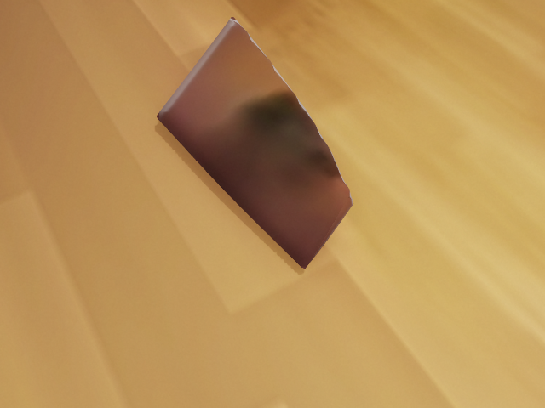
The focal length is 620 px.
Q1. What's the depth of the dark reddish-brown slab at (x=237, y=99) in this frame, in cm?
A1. 65.9 centimetres

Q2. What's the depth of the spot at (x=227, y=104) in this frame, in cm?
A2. 65.5 centimetres

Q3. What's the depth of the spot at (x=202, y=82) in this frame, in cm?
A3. 68.3 centimetres

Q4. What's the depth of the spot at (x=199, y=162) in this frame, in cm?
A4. 62.3 centimetres

